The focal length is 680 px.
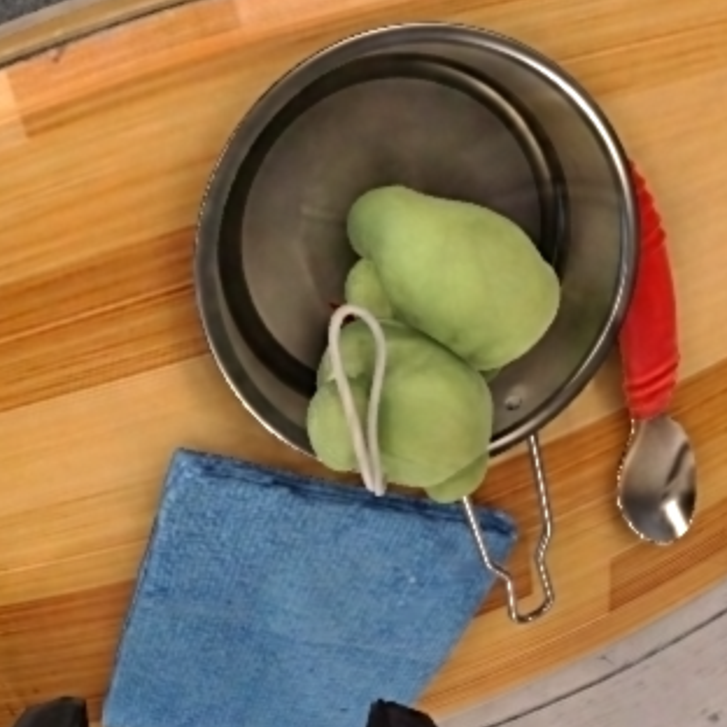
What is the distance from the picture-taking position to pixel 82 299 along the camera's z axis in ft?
0.485

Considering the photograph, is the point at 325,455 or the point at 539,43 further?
the point at 539,43

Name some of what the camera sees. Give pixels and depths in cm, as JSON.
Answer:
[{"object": "spoon", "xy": [658, 464], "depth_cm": 21.3}, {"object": "blue towel", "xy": [229, 565], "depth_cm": 17.6}]

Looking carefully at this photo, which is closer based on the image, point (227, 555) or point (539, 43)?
point (539, 43)

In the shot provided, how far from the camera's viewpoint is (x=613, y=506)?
0.712ft

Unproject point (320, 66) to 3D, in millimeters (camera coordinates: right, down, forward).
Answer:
(-7, -54, 115)

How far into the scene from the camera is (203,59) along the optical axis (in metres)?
0.135

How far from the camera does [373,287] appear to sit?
0.442 ft

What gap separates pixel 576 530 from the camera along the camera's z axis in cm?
21.6

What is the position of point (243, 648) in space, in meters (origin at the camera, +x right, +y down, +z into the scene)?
(-0.033, 0.086, 0.189)

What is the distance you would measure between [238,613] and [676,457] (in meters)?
0.148

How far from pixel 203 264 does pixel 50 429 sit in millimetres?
71

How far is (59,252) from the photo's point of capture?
14.2 centimetres

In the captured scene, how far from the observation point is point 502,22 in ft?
0.487

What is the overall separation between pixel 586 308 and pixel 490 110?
0.174ft

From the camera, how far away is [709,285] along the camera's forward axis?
194 millimetres

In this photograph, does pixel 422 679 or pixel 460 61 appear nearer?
pixel 460 61

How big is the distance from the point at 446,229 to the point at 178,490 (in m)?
0.091
